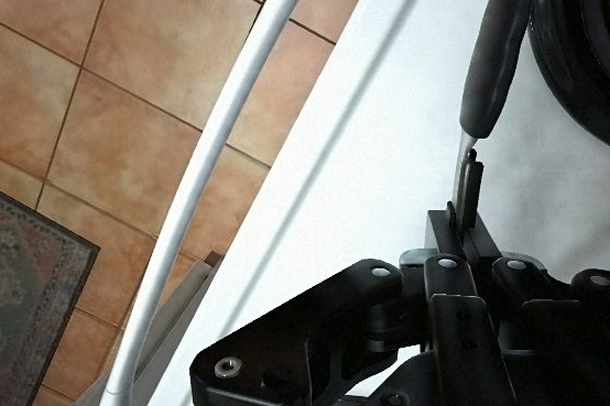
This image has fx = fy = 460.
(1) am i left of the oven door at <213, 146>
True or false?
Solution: false
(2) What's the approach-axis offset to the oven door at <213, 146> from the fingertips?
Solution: Roughly 5.8 in ahead of the tips.
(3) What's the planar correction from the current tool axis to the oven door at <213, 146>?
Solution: You'd move 5.5 in to the left and 0.4 in down.
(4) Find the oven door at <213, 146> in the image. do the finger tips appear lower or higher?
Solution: The finger tips are lower in the image.
